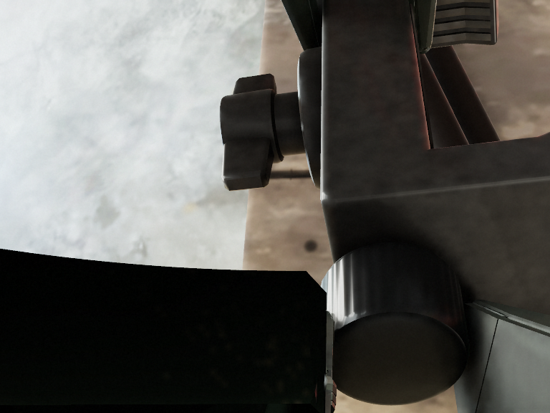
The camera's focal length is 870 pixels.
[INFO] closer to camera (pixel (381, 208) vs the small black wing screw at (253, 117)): Pixel (381, 208)
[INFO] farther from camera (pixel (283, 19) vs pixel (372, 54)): Pixel (283, 19)
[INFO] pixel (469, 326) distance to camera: 4.0 inches
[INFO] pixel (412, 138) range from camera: 4.2 inches
